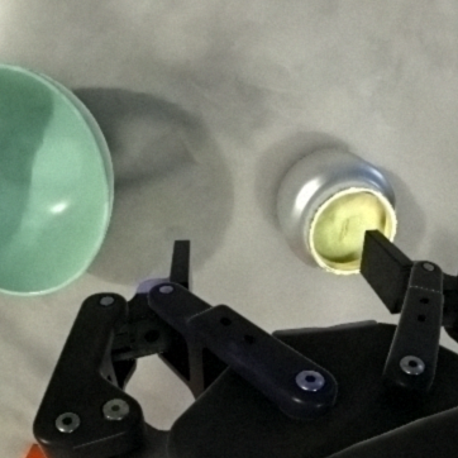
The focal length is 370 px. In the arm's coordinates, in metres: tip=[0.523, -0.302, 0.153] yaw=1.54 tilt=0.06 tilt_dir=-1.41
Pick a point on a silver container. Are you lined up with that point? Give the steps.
Silver container: pixel (309, 214)
Where the gripper would land: (257, 183)
Gap right in the image ≈ 0.026 m
Gap up in the image ≈ -0.004 m
Image right, in the arm's axes = (cos(yaw), sin(yaw)) = (cos(1.54), sin(1.54)) = (0.031, 1.000)
Image up, in the arm's axes = (-sin(yaw), cos(yaw)) = (-1.000, 0.031)
Move = gap right × image right + gap up × image up = 0.026 × (0.031, 1.000) + (-0.004) × (-1.000, 0.031) = (0.005, 0.026) m
Target = tip + move = (0.523, -0.302) + (0.005, 0.026) = (0.528, -0.276) m
Distance to move = √(0.005² + 0.026²) = 0.026 m
Lined up (within 0.02 m)? 0.026 ≥ 0.02, so no
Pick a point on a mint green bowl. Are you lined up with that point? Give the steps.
Mint green bowl: pixel (24, 190)
Where the gripper would land: (257, 183)
Gap right in the image ≈ -0.182 m
Gap up in the image ≈ 0.003 m
Image right, in the arm's axes = (cos(yaw), sin(yaw)) = (cos(1.54), sin(1.54)) = (0.031, 1.000)
Image up, in the arm's axes = (-sin(yaw), cos(yaw)) = (-1.000, 0.031)
Move = gap right × image right + gap up × image up = -0.182 × (0.031, 1.000) + 0.003 × (-1.000, 0.031) = (-0.009, -0.182) m
Target = tip + move = (0.523, -0.302) + (-0.009, -0.182) = (0.514, -0.484) m
Distance to move = √((-0.009)² + (-0.182)²) = 0.182 m
Lined up (within 0.02 m)? 0.182 ≥ 0.02, so no
